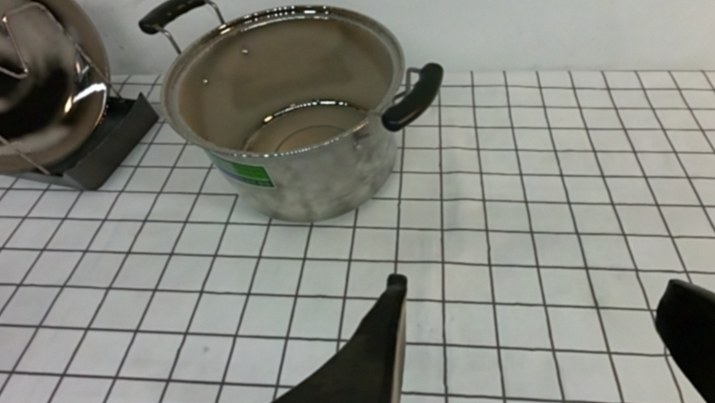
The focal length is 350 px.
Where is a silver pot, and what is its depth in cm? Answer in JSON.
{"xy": [237, 95], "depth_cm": 41.8}
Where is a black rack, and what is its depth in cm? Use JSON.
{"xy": [114, 147], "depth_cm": 42.5}
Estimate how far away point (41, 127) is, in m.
0.432
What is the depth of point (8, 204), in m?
0.407
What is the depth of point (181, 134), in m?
0.281
